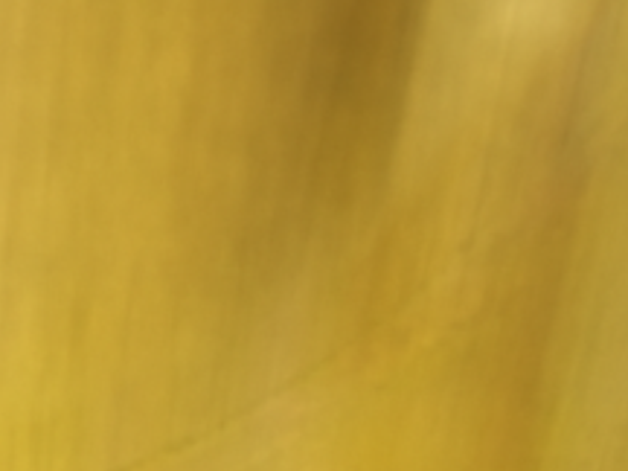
Relative to the camera, the surface at 370,280 sits at a depth of 0.207 m.
The depth of the surface at 216,329 is 0.209 m.
Measured from the camera, the surface at 312,106 is 0.194 m away.
The 3D distance between the surface at 353,71 and the surface at 216,329 comes to 0.038 m.
